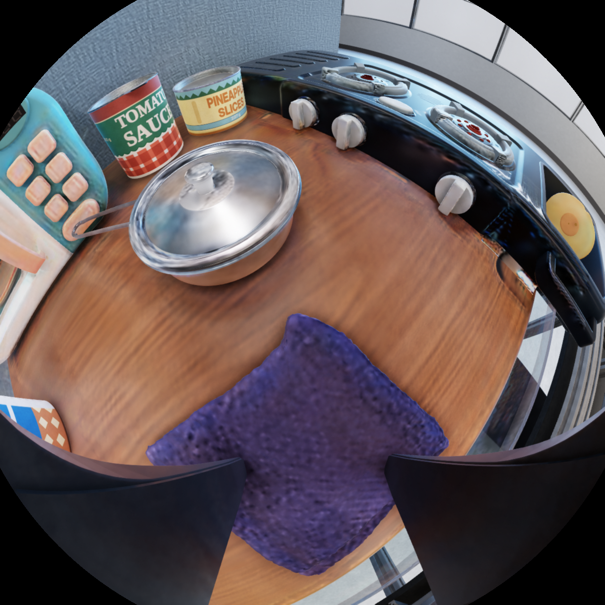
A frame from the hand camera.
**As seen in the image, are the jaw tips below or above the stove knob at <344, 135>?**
below

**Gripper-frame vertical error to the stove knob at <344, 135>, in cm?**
18 up

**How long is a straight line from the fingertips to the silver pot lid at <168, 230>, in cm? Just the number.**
13

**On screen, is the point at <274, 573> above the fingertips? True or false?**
false

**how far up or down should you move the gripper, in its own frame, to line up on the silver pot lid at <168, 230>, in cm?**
10 up

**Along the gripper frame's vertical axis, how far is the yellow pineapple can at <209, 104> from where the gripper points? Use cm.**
22 up

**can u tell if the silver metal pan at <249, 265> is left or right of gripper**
left

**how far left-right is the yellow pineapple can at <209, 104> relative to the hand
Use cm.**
9 left

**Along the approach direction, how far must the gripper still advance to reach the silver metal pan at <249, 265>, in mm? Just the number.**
47

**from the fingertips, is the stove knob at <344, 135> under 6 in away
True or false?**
false

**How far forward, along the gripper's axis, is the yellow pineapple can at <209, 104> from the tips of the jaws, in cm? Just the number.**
11

